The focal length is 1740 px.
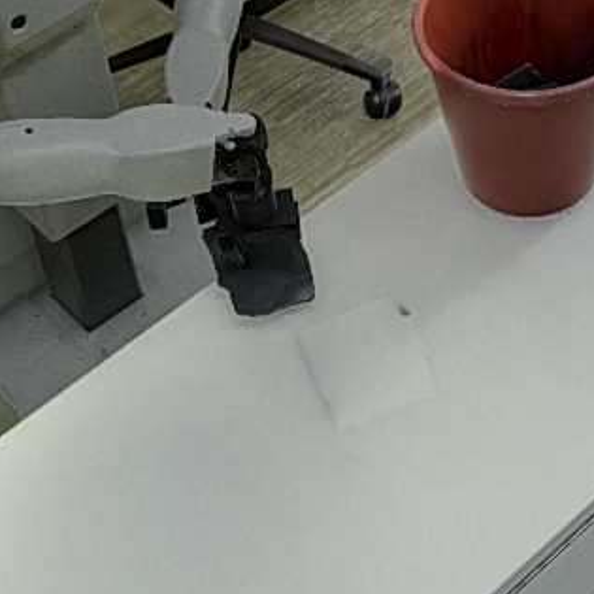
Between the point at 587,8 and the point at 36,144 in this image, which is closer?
the point at 36,144

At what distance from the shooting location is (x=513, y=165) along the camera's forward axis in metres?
2.30

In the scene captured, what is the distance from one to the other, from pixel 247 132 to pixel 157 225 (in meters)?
0.35

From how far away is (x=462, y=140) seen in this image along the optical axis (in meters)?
2.32

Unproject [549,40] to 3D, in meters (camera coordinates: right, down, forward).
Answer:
(0.357, -0.362, 2.434)

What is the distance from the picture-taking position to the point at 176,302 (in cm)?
306.0

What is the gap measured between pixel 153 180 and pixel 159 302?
924 mm

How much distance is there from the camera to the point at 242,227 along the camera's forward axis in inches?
89.79

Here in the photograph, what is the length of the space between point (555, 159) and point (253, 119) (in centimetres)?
41.5

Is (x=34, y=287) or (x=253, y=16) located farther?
(x=253, y=16)

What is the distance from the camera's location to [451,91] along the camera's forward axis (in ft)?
7.36

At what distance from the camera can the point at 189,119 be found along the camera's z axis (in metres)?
2.16

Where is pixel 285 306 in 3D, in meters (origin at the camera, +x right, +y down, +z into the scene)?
(-0.015, 0.012, 2.332)

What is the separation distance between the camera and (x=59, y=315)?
120.83 inches

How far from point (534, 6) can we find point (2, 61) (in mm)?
760

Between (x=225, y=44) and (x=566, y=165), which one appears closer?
(x=566, y=165)

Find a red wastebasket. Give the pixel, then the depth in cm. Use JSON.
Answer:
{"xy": [579, 42], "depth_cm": 240.9}

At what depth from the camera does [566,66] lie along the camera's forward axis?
2450mm
